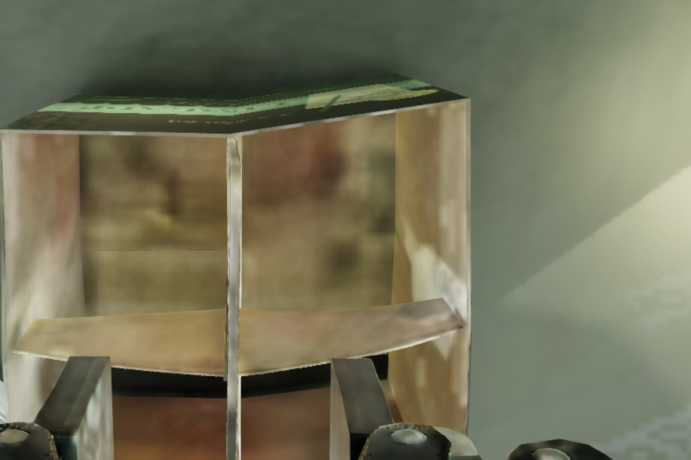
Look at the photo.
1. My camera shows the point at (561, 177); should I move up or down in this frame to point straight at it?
Up
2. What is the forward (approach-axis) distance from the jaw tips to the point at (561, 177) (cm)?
16.5 cm
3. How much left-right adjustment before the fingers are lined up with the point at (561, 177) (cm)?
11.3 cm to the right
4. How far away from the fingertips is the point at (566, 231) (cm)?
20.2 cm
